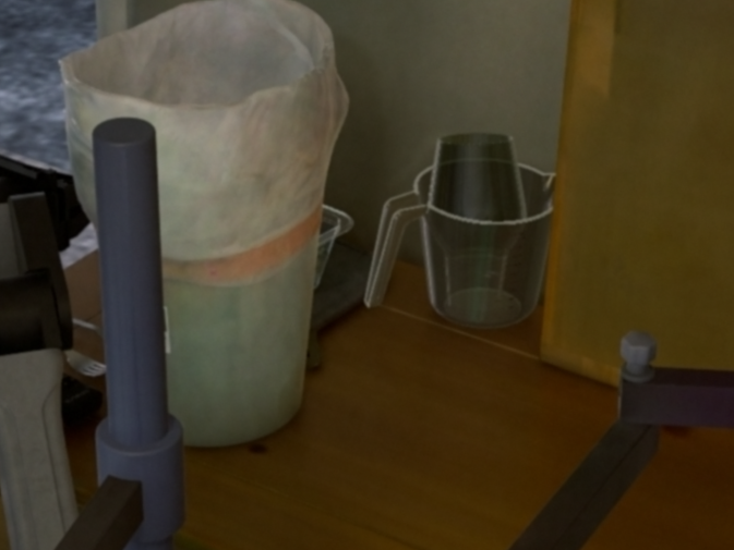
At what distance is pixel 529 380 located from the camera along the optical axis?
206.4 centimetres

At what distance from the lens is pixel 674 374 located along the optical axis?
47.34 inches

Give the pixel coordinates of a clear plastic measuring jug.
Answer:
(505, 269)

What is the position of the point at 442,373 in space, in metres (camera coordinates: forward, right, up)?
(2.074, 0.067, -0.087)

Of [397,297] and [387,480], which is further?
[397,297]

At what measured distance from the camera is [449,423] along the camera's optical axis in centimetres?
200.0

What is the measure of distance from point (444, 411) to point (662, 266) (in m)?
0.23

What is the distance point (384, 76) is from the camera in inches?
87.19

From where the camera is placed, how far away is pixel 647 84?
1.93 m

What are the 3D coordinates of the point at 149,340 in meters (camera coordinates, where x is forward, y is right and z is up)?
(1.132, -0.105, -0.032)

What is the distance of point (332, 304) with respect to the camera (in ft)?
7.09

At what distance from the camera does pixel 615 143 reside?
196.8cm

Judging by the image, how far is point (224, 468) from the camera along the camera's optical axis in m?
1.93

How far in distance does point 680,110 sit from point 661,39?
0.06m

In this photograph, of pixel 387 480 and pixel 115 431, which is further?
pixel 387 480

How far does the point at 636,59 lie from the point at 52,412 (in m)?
0.58

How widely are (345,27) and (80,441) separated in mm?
502

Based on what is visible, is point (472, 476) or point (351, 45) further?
point (351, 45)
